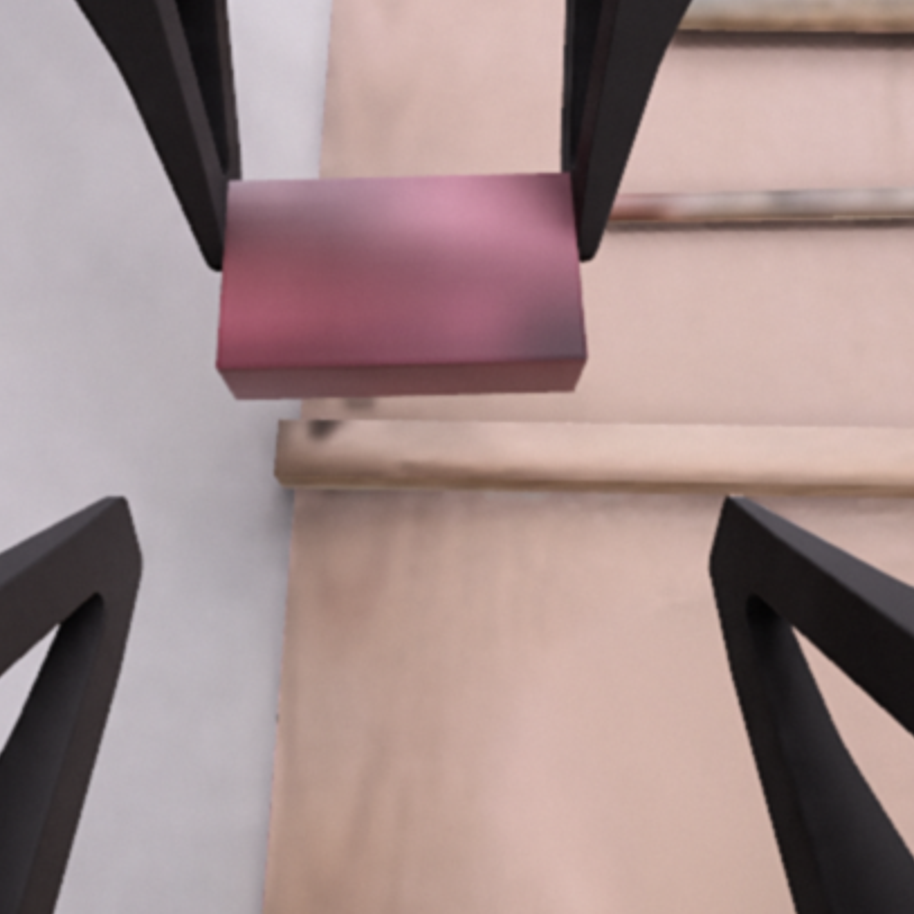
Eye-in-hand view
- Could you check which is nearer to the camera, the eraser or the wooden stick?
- The eraser.
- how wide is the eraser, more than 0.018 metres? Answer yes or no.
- Yes.
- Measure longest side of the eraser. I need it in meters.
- 0.057 metres.
